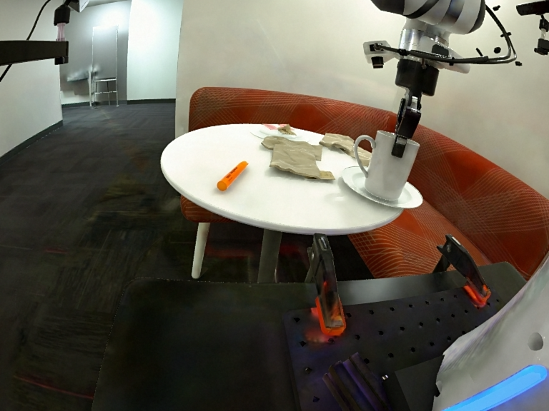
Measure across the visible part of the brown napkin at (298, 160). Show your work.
Real size ~ 10.7 cm
Edges: (272, 154), (317, 166)
Apparent size = sqrt((317 - 272)**2 + (166 - 154)**2) = 47 px
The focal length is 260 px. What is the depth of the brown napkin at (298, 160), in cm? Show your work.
Depth = focal length * real size / apparent size = 260 * 10.7 / 47 = 59.2 cm
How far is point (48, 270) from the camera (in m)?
1.01
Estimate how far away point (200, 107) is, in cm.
127.4
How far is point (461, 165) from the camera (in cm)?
101.2
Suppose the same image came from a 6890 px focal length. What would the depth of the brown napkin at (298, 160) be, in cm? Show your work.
Depth = focal length * real size / apparent size = 6890 * 10.7 / 47 = 1568.6 cm
